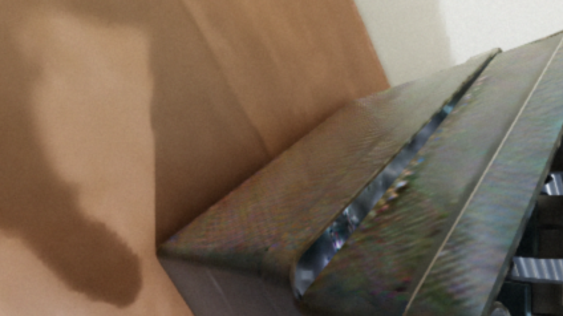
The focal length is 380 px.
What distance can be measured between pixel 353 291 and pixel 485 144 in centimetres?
7.1

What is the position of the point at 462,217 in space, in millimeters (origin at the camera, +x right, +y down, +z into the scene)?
(44, 15, 94)

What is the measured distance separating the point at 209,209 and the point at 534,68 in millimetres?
158

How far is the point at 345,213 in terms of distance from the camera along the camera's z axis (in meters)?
0.271

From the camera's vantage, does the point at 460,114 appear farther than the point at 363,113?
No

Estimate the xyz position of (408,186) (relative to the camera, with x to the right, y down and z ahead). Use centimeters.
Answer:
(4.2, 1.0, 12.7)

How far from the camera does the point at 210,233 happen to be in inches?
6.22

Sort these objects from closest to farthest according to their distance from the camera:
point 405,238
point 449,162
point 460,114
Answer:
1. point 405,238
2. point 449,162
3. point 460,114

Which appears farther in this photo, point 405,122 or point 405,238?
point 405,122

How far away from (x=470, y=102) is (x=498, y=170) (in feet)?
0.235

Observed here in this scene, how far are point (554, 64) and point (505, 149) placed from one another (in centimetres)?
6.5

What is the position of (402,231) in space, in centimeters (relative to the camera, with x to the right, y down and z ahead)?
(3.3, 2.1, 10.4)

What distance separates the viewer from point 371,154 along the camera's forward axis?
0.151 metres

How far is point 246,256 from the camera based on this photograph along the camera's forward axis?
12.0 centimetres

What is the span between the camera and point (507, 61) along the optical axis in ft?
0.637

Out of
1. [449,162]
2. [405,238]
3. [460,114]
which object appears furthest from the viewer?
[460,114]

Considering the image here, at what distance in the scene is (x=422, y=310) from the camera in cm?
7.3

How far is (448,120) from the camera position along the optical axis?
16.4 cm

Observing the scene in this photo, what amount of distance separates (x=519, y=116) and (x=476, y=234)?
6.3cm

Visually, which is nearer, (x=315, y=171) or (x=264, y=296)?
(x=264, y=296)

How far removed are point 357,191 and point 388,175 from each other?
19.3 cm

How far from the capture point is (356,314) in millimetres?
84

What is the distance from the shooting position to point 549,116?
120 mm
